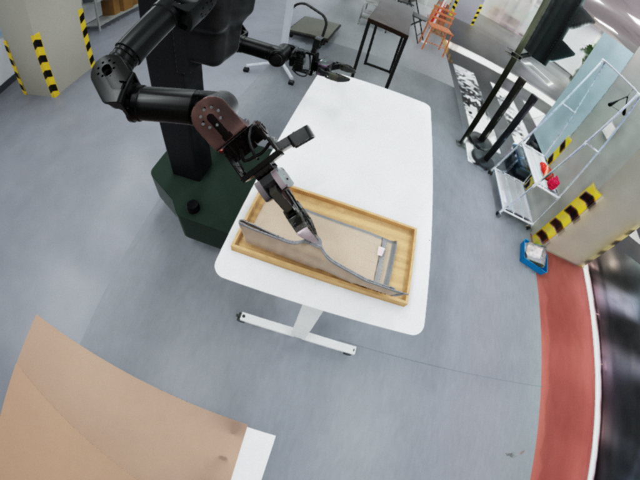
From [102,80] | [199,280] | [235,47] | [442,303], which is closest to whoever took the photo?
[102,80]

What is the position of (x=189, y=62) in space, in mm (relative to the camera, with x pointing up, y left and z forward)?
(621, 458, 849)

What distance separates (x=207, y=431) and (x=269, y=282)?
956 mm

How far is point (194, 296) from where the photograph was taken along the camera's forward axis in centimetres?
146.5

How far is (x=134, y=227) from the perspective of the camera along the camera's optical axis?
1.58m

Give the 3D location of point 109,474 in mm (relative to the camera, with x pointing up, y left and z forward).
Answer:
(-1145, 1026, 877)

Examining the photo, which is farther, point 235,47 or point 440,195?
point 440,195

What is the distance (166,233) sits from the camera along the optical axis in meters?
1.61

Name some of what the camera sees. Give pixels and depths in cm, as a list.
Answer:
- beige fabric [342, 241]: 84.7 cm
- wooden tray [398, 263]: 85.3 cm

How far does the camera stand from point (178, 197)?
137.9cm

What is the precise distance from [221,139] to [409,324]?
651 millimetres

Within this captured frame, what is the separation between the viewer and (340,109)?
1.20m

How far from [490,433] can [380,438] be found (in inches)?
29.03

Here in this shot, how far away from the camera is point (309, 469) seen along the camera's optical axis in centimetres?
113.1

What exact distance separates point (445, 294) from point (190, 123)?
171.6 cm

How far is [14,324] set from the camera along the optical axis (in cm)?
107.6

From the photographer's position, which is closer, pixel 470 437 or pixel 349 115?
pixel 349 115

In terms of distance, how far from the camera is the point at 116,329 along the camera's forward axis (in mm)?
1274
